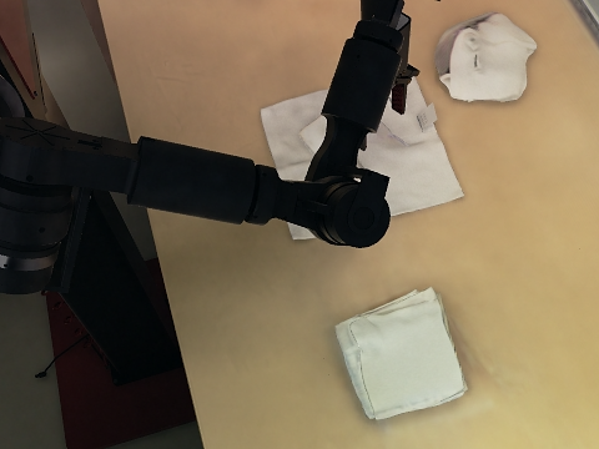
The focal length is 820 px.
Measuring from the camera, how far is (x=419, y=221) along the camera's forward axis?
4.598ft

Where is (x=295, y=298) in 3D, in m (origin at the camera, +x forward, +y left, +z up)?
(1.345, 0.007, -0.121)

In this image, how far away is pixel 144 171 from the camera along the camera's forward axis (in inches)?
32.60

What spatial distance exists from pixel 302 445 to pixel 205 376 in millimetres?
190

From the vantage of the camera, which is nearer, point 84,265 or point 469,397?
point 469,397

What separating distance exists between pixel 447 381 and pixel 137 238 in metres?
1.314

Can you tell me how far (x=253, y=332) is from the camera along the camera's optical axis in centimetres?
132.0

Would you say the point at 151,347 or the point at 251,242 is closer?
the point at 251,242

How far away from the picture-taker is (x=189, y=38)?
65.58 inches

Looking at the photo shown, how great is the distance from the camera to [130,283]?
1.700 m

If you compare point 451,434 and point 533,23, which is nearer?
point 451,434

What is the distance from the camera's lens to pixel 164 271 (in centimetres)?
139.2

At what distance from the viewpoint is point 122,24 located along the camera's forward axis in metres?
1.701

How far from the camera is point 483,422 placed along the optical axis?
121.6 centimetres

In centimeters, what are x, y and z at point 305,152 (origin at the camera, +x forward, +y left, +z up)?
(149.1, -1.0, 13.0)

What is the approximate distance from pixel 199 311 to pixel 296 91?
1.577 ft

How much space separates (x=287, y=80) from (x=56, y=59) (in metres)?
1.364
